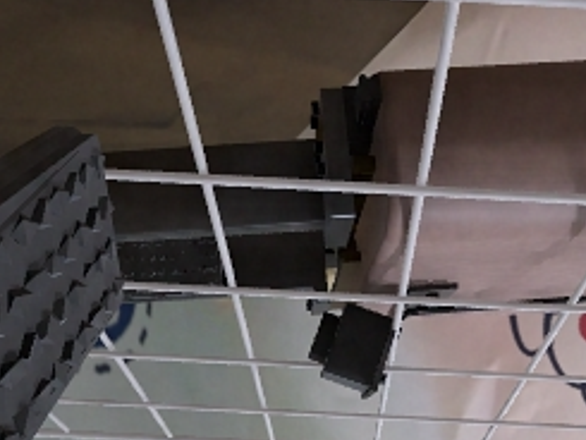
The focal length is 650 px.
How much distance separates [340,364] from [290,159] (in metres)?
0.066

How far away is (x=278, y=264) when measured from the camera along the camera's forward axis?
26.2 cm

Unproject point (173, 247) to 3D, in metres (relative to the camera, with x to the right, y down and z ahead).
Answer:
(-0.045, 0.012, 0.262)

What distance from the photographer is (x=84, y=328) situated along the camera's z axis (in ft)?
0.268

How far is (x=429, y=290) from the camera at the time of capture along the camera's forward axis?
0.689 feet

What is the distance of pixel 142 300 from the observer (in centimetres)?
25.8

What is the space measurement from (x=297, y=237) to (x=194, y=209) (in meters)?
0.084

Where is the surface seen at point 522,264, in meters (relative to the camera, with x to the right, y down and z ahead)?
(0.073, 0.014, 0.198)

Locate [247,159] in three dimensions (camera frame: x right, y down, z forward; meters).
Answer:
(-0.012, -0.017, 0.193)

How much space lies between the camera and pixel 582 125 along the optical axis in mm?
162

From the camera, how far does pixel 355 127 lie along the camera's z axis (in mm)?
175

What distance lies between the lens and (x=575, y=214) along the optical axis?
0.165 m

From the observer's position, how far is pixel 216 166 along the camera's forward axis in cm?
19.3

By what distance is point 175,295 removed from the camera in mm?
256
